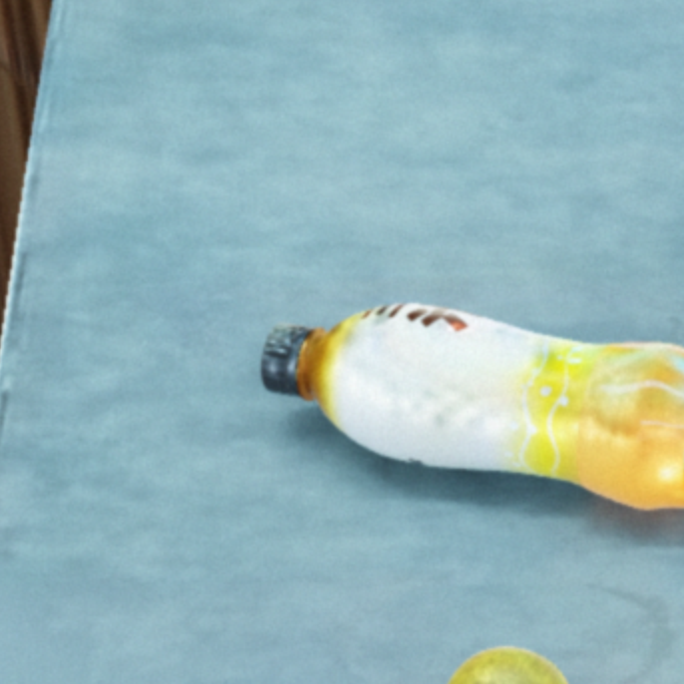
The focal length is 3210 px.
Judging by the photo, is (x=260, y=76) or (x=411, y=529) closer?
(x=411, y=529)

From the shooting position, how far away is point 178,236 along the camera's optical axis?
1528 millimetres

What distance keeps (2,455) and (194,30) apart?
379 millimetres

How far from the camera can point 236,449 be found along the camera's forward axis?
1.383 metres

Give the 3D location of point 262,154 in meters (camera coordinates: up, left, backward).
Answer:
(0.093, 0.039, -1.585)

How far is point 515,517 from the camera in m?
1.329

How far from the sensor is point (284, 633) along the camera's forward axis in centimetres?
127.8

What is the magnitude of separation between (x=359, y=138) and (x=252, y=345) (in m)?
0.183

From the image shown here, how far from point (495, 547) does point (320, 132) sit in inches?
13.74

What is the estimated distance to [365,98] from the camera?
162.3 cm

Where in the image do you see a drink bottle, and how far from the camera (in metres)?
(477, 399), 1.317 metres

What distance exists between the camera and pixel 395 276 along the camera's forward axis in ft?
4.875

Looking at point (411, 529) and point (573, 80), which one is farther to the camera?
point (573, 80)

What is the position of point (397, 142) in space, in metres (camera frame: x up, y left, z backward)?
(0.098, -0.028, -1.585)

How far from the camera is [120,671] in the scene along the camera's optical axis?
4.154 ft

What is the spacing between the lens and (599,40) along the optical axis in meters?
1.654

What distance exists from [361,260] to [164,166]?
13.7 cm
